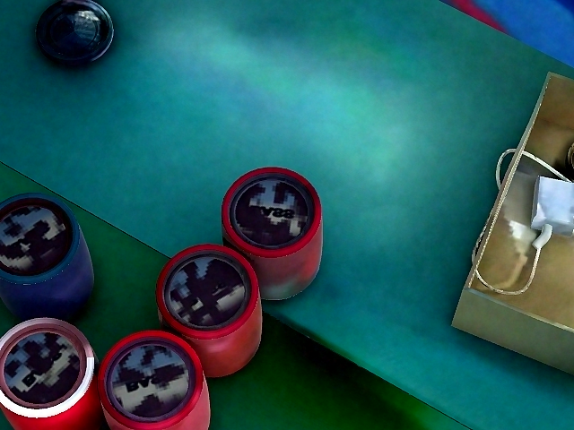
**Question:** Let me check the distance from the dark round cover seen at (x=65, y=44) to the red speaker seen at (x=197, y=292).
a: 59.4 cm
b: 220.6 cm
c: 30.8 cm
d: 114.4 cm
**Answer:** c

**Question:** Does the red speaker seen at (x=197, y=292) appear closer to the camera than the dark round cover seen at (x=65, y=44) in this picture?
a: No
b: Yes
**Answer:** b

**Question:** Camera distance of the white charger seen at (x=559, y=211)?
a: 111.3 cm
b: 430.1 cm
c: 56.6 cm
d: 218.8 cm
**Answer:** a

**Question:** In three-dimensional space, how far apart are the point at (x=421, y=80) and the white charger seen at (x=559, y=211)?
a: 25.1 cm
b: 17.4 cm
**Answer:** b

